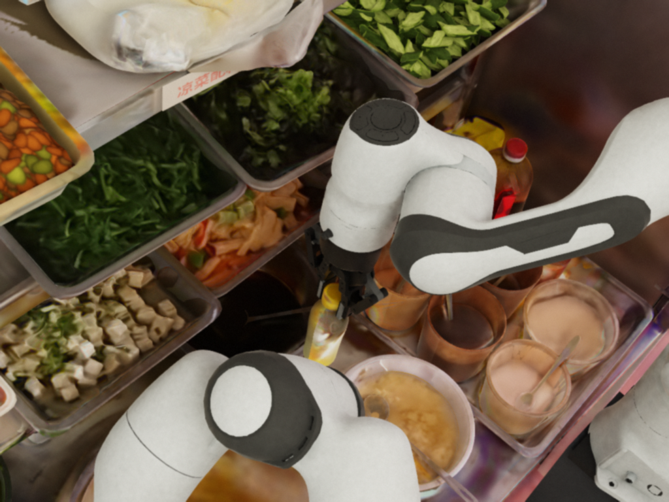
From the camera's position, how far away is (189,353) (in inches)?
44.43

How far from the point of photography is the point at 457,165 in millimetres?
1110

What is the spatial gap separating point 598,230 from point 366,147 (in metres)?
0.245

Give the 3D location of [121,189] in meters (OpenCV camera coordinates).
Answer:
(-0.250, -0.072, 1.245)

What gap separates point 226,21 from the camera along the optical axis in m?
1.127

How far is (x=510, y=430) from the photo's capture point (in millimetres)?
1681

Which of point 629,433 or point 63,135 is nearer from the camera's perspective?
point 63,135

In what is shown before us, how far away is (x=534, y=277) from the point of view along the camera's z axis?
1.764 metres

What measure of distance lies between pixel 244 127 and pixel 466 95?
625 mm

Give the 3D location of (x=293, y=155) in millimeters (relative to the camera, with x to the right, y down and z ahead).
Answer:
(-52, -120, 1344)

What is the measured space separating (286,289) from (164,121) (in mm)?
509

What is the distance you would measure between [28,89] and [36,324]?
16.72 inches

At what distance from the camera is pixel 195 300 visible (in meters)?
1.449

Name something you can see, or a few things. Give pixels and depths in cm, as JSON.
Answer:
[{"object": "spoon", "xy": [522, 399], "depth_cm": 167.6}]

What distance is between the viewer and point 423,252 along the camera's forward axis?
3.471ft

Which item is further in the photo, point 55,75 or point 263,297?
point 263,297

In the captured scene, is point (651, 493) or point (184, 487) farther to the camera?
point (651, 493)

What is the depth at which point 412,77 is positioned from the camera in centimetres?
142.9
